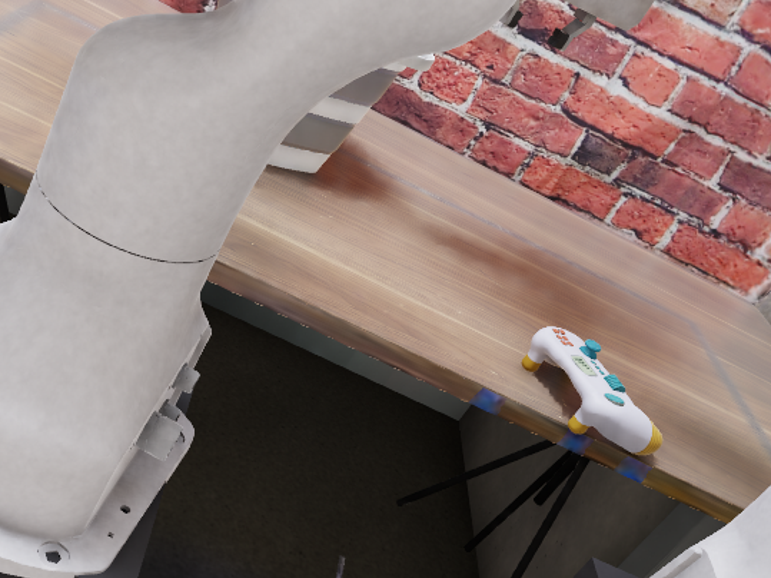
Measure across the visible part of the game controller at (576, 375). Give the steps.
True size ≈ 15.5 cm
Edges: (541, 329), (635, 454)
Apparent size = √((635 - 541)² + (454 - 329)²) = 156 px
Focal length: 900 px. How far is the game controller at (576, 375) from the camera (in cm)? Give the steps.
Distance from the camera = focal length × true size / apparent size = 900 × 15.5 / 156 = 89.4 cm
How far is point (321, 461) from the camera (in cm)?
218.2
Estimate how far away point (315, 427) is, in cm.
228.6
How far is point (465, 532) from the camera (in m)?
2.213
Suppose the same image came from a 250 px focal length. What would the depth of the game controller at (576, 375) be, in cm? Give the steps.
Distance from the camera = focal length × true size / apparent size = 250 × 15.5 / 156 = 24.8 cm
